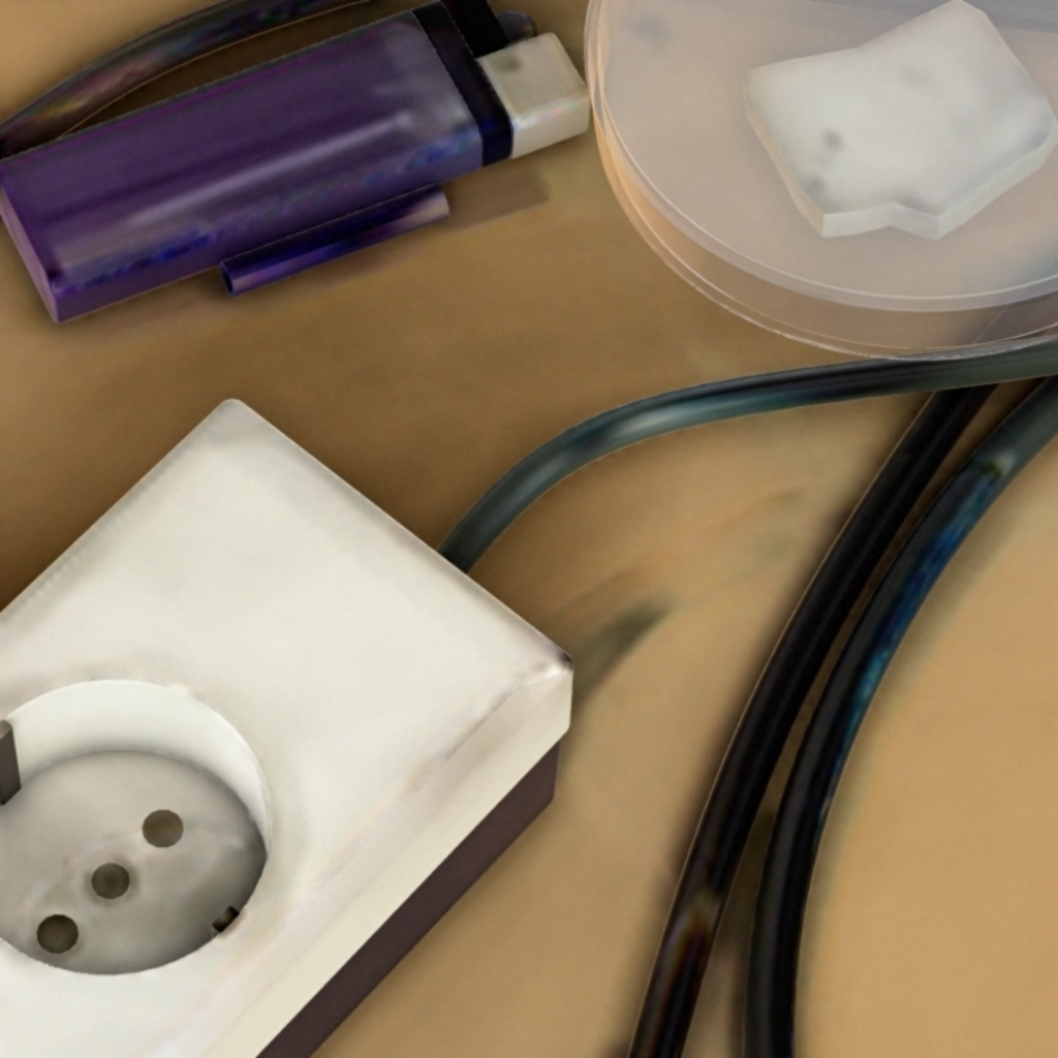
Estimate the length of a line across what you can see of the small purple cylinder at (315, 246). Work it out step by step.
Real size ≈ 3.4 cm
Edge pixels: (224, 280), (446, 198)
Size in pixels = √((446 - 224)² + (280 - 198)²) = 237 px
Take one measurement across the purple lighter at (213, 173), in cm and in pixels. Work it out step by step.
Real size ≈ 8.4 cm
Edge pixels: (16, 246), (562, 46)
Size in pixels = √((562 - 16)² + (246 - 46)²) = 581 px
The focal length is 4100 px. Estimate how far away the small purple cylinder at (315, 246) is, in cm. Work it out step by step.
Depth = focal length · real size / size in pixels = 4100 · 3.4 / 237 = 58.8 cm
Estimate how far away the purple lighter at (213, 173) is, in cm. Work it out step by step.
Depth = focal length · real size / size in pixels = 4100 · 8.4 / 581 = 59.3 cm
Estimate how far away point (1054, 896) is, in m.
0.541
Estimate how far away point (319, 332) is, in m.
0.578
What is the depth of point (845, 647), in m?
0.551
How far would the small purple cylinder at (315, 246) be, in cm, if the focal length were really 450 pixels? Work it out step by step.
Depth = focal length · real size / size in pixels = 450 · 3.4 / 237 = 6.5 cm
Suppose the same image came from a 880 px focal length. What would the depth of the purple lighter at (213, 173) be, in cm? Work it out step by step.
Depth = focal length · real size / size in pixels = 880 · 8.4 / 581 = 12.7 cm
